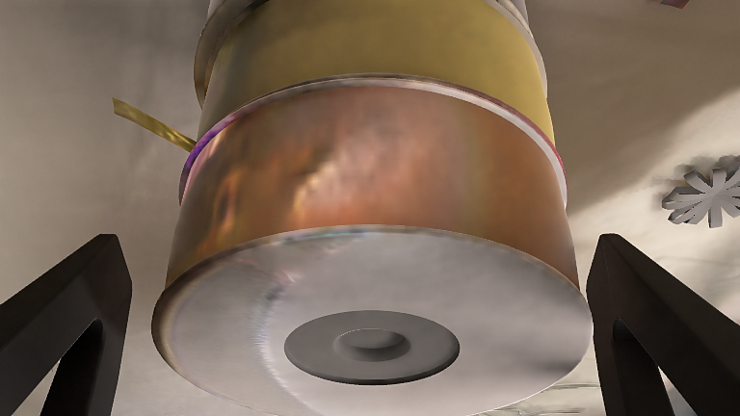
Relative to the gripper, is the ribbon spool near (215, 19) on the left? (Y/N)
Y.

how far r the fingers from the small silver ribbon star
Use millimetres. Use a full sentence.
Right now, the small silver ribbon star is 136 mm from the gripper tips.

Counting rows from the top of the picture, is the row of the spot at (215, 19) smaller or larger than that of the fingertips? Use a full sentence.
The row number is smaller for the spot at (215, 19).

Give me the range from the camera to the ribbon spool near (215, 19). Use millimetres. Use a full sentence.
The ribbon spool near (215, 19) has a depth from the camera of 130 mm.

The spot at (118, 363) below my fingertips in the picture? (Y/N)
Y.

